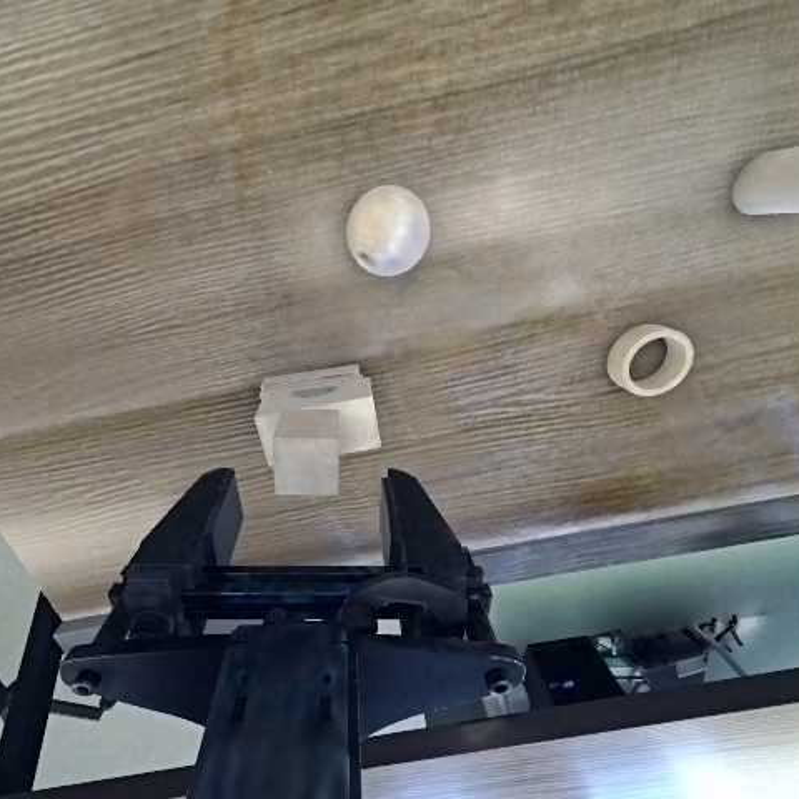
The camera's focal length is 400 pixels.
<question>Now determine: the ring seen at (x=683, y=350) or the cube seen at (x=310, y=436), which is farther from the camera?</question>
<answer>the ring</answer>
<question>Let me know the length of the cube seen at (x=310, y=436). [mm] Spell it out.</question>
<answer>forty-one millimetres</answer>
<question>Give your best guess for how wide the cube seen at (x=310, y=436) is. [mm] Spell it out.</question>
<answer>twenty-nine millimetres</answer>
